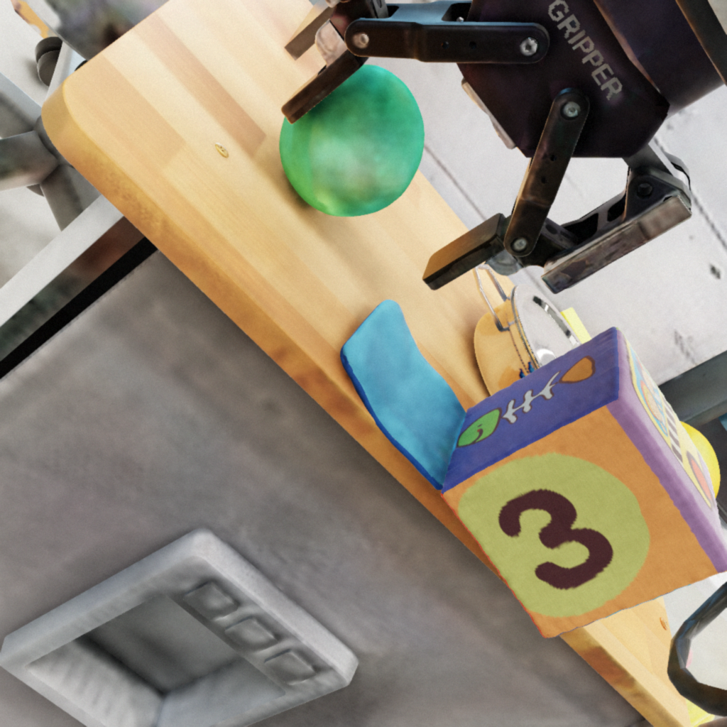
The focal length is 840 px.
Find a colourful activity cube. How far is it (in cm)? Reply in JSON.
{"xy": [574, 493], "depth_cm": 29.7}
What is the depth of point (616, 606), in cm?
30.9
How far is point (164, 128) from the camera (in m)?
0.301
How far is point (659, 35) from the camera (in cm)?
24.1
